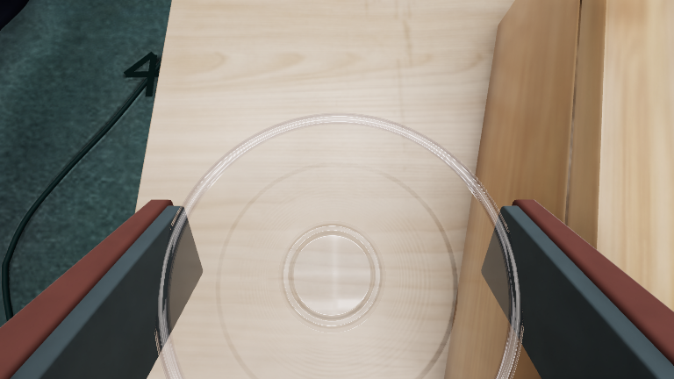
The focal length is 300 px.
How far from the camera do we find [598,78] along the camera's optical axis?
0.094 m

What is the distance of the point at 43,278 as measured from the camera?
2.606 feet

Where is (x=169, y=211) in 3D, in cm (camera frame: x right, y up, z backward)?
(-3.4, -0.5, -6.0)

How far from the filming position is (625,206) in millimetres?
82

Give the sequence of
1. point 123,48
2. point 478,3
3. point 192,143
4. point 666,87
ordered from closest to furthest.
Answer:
point 666,87 → point 192,143 → point 478,3 → point 123,48

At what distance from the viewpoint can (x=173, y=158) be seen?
6.91 inches

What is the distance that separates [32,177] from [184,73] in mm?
1034

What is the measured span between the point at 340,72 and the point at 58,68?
1.219 metres

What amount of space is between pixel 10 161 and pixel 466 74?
1244 millimetres

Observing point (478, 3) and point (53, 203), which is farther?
point (53, 203)

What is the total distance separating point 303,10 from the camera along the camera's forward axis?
20.3cm

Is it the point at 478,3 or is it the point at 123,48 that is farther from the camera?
the point at 123,48

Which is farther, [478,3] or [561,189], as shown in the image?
[478,3]

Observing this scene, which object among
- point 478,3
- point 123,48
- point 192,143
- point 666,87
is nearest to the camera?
point 666,87

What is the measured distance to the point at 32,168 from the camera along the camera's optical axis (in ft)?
2.863

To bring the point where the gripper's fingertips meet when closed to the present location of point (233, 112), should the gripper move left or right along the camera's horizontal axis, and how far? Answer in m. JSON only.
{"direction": "left", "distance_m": 0.064}

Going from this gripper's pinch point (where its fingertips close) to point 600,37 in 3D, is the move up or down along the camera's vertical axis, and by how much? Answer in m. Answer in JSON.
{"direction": "up", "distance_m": 0.057}

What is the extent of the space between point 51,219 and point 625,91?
116.0cm

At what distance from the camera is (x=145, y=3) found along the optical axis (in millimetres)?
1027

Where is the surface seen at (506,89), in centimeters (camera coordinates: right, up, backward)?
(9.1, 5.4, -16.0)

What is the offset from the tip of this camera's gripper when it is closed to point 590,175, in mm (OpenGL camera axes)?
(73, 12, -13)

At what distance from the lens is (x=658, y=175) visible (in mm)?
84

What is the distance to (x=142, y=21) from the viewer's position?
3.304ft

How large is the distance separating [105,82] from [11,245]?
0.527 meters

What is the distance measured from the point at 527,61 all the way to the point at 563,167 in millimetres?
72

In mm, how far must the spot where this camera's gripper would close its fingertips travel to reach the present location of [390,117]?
124

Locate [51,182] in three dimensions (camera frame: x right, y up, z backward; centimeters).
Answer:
(-82.3, 2.1, -86.2)
